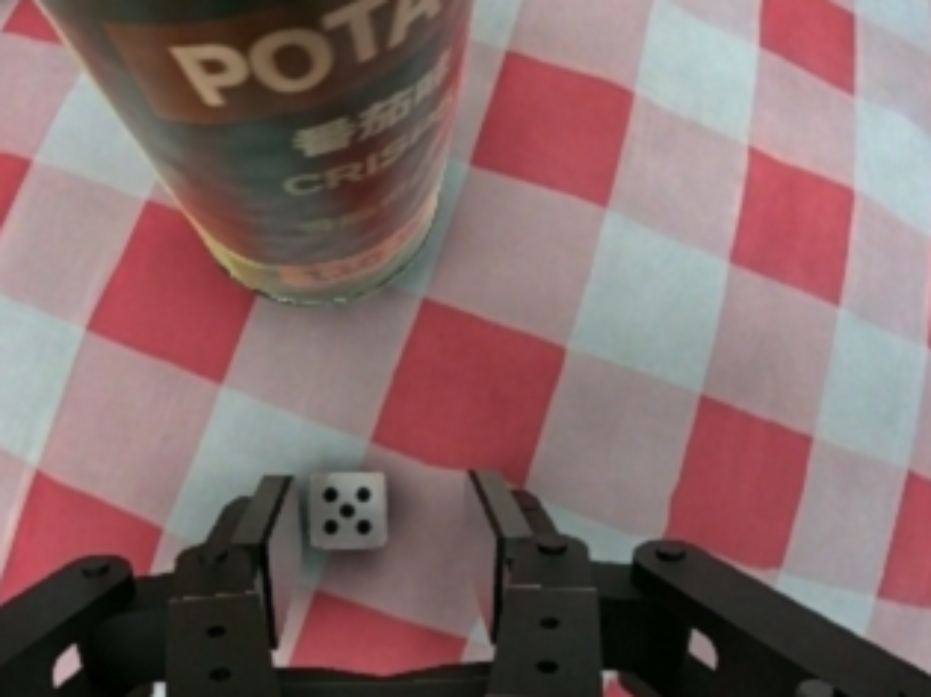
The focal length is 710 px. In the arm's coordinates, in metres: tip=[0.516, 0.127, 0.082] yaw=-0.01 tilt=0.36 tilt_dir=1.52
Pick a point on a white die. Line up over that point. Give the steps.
White die: pixel (362, 518)
Where the gripper would land: (381, 521)
Error right in the image ≈ -0.004 m
Error up in the image ≈ 0.001 m
Image right, in the arm's axes = (cos(yaw), sin(yaw)) = (cos(-0.01), sin(-0.01)) = (1.000, -0.010)
Image up, in the arm's axes = (-sin(yaw), cos(yaw)) = (0.010, 1.000)
Move = error right · image right + error up · image up = -0.004 · (1.000, -0.010) + 0.001 · (0.010, 1.000) = (-0.004, 0.001) m
Goal = tip + move = (0.516, 0.127) + (-0.004, 0.001) = (0.512, 0.128) m
Length of the move = √((-0.004)² + 0.001²) = 0.004 m
Lined up before the move (within 0.02 m)? 0.004 < 0.02, so yes
